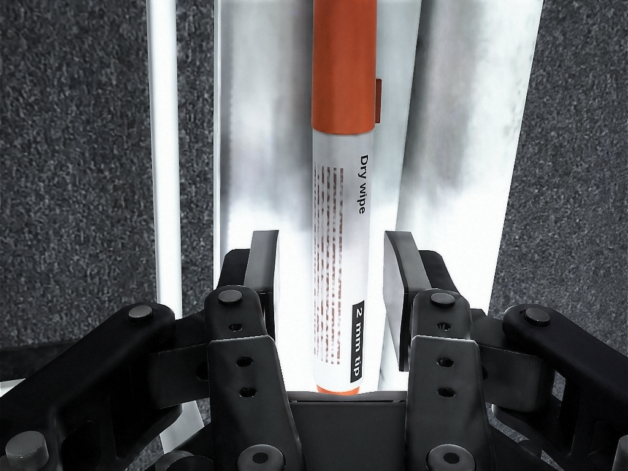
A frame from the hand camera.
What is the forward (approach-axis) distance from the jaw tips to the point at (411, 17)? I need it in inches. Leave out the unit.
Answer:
1.6
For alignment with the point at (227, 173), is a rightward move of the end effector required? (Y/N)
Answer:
N
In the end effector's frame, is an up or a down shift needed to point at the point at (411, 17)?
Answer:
up
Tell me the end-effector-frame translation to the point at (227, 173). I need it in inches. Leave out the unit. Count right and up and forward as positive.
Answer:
[-1.2, 0.8, 0.8]
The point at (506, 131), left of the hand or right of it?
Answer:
right
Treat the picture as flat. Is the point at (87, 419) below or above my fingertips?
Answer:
below
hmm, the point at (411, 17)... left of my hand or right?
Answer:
right
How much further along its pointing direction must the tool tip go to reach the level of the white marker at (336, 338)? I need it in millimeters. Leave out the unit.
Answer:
14
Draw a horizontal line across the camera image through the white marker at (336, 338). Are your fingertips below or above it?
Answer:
above
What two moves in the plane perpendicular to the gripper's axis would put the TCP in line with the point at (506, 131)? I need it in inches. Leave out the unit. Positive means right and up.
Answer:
[2.1, 1.2]
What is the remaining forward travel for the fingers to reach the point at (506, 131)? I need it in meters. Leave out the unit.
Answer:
0.025
